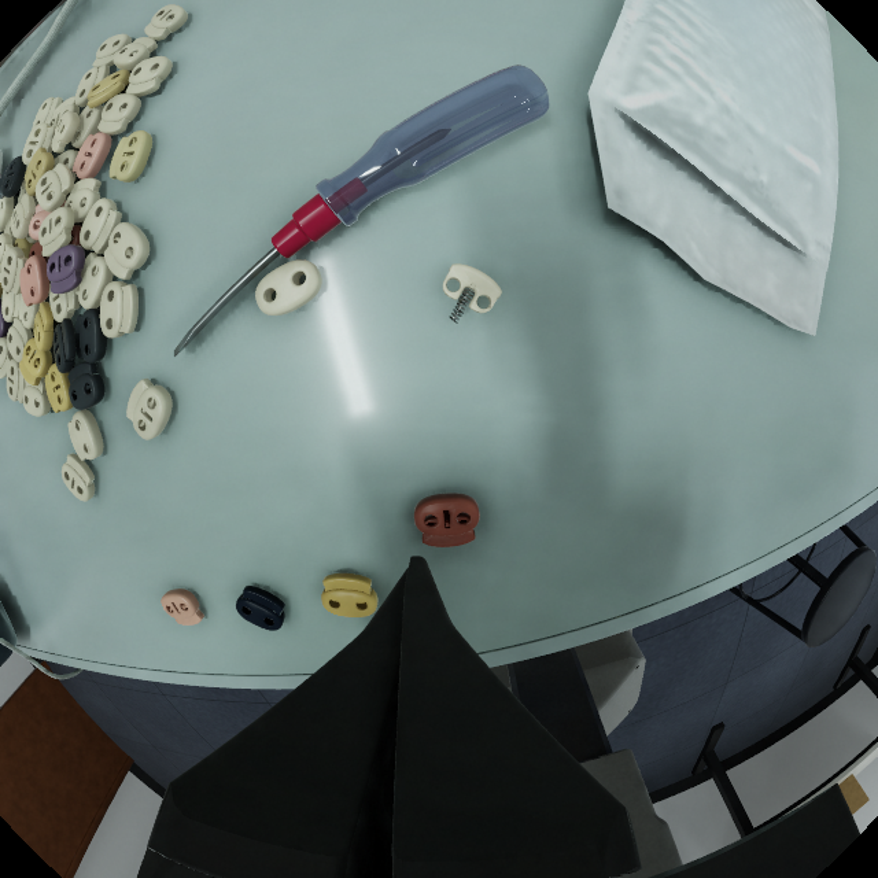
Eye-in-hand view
Prompt: For alignment with the cord lock located at (15, 283), is a rightward move of the end effector required? Return a boolean.
Response: false

Prompt: How far are the pincers' tips from the dark cord lock located at (81, 395)? Tell me briefly.
Response: Around 135 millimetres, I'd say.

Prompt: If the jaws kept going straight ahead, would they pass within 50 millimetres of pixel (685, 557)? Return a boolean.
Response: false

Prompt: In the wrist camera image, what side-to-side and up-down translation aligns the tool tip with pixel (785, 232)? Tell me briefly.
Response: It needs 125 millimetres to the right and 100 millimetres up.

Prompt: How much should the end effector move right or left, up or down, and forward or back to get to the white paper packaging located at (712, 150)? Reply in plain English.
Response: 90 millimetres to the right, 120 millimetres up and 35 millimetres forward to reach the white paper packaging located at (712, 150).

Prompt: By how much should the gripper move forward to bring its tips level with the white cord lock located at (85, 439)? Tell me briefly.
Response: About 26 millimetres along the axis.

Prompt: Do we move right or left to line up with the white cord lock located at (85, 439)? Tell me briefly.
Response: I'm going with left.

